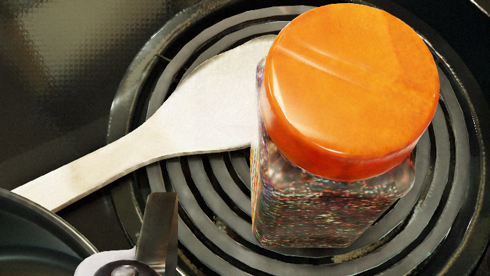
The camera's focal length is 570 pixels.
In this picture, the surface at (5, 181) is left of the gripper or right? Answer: left
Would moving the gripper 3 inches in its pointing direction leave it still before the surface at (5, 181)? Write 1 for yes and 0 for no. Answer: 1
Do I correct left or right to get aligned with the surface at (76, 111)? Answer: left
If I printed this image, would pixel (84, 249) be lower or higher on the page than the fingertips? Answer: lower
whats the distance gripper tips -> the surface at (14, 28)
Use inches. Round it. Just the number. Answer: 11
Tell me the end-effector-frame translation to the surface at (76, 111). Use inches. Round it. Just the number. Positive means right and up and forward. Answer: -5, -1, 7
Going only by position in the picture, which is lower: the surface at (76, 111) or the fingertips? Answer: the fingertips
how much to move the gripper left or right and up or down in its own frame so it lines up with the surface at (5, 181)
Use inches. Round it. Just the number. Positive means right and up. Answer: -6, -2
